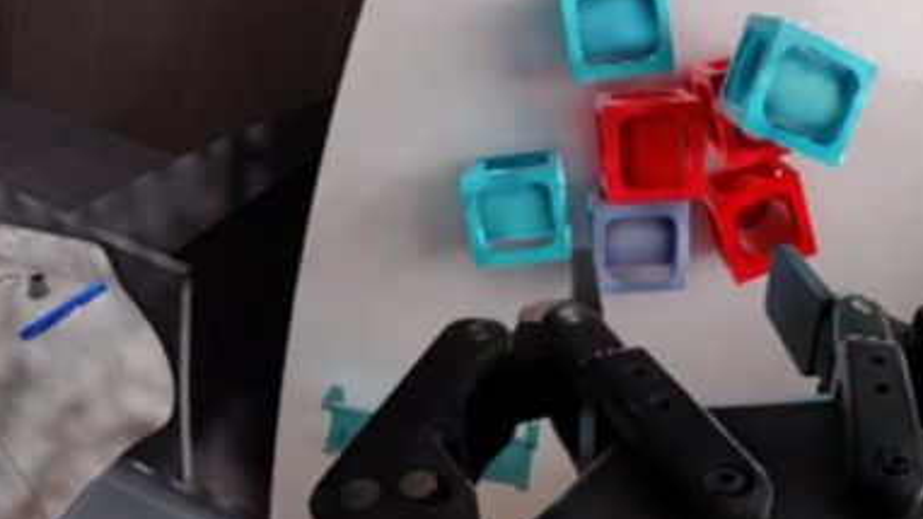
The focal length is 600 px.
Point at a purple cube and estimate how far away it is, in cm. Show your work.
Pixel: (617, 240)
Endpoints: (590, 238), (688, 238)
Size in pixels = 688 - 590 = 98 px
Real size ≈ 4.6 cm
Depth = focal length × real size / size in pixels = 600 × 4.6 / 98 = 28.2 cm
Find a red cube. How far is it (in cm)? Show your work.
Pixel: (658, 124)
Endpoints: (599, 148), (702, 142)
Size in pixels = √((702 - 599)² + (148 - 142)²) = 103 px
Real size ≈ 4.6 cm
Depth = focal length × real size / size in pixels = 600 × 4.6 / 103 = 26.8 cm
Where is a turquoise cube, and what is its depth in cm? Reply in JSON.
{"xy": [791, 66], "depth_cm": 20.8}
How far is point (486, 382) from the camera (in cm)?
11.6
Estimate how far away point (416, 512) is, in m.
0.07
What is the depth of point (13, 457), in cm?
21.8
